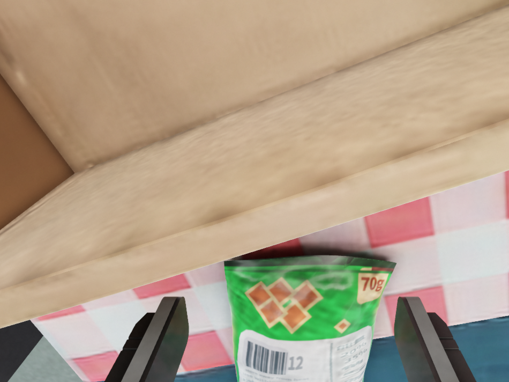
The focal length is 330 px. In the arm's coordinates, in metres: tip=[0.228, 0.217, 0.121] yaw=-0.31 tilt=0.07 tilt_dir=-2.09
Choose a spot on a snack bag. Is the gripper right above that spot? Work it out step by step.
Snack bag: pixel (314, 358)
Going straight down, the gripper lands at: (294, 207)
Gap right in the image ≈ 0.012 m
Gap up in the image ≈ -0.084 m
Image right, in the arm's axes = (cos(yaw), sin(yaw)) = (cos(-0.31), sin(-0.31)) = (0.952, -0.305)
Image up, in the arm's axes = (-sin(yaw), cos(yaw)) = (0.305, 0.952)
Move = gap right × image right + gap up × image up = 0.012 × (0.952, -0.305) + (-0.084) × (0.305, 0.952) = (-0.014, -0.084) m
New position = tip + move = (0.228, 0.217) + (-0.014, -0.084) = (0.214, 0.133) m
Distance to move = √((-0.014)² + (-0.084)²) = 0.085 m
Lined up (within 0.02 m)? 0.085 ≥ 0.02, so no
